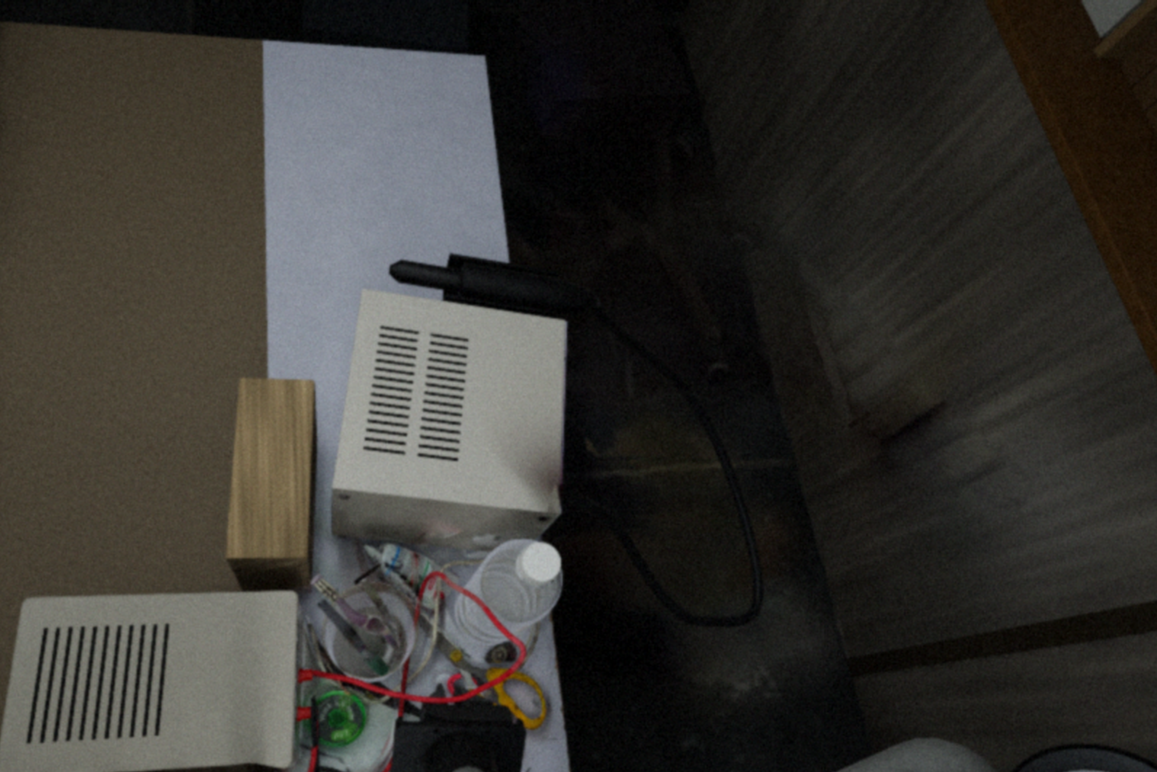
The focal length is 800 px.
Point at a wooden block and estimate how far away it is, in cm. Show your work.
Pixel: (255, 522)
Opposite edges: (231, 483), (315, 487)
Apparent size = √((315 − 231)² + (487 − 483)²) = 84 px
Actual size ≈ 6.9 cm
Distance from the camera = focal length × actual size / apparent size = 800 × 6.9 / 84 = 65.7 cm
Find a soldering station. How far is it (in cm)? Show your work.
Pixel: (480, 413)
Opposite edges: (442, 546), (464, 296)
Apparent size = √((464 − 442)² + (546 − 296)²) = 251 px
Actual size ≈ 23.4 cm
Distance from the camera = focal length × actual size / apparent size = 800 × 23.4 / 251 = 74.6 cm
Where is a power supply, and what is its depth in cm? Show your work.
Pixel: (173, 656)
Opposite edges: (150, 594), (154, 770)
Apparent size = √((154 − 150)² + (770 − 594)²) = 176 px
Actual size ≈ 12.0 cm
Distance from the camera = focal length × actual size / apparent size = 800 × 12.0 / 176 = 54.5 cm
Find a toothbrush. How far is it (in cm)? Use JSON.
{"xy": [361, 620], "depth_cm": 66.7}
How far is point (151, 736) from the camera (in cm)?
55.2
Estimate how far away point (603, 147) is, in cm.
199.9
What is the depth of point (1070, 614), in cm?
113.0
